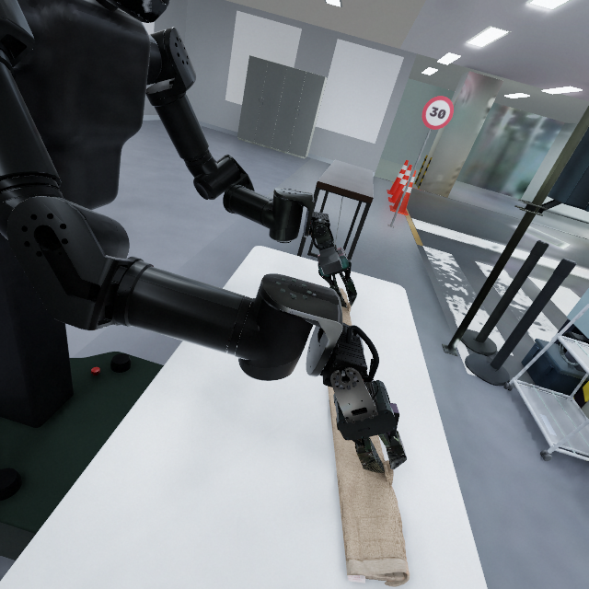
- true distance the post located at x=489, y=367 to the point at x=444, y=496: 210.5 cm
- deeper object, the rack located at x=551, y=408 vs the point at x=444, y=496: the rack located at x=551, y=408
- viewer distance to the post located at x=489, y=367: 239.4 cm
- the point at x=413, y=523 z distance from camera: 54.7 cm
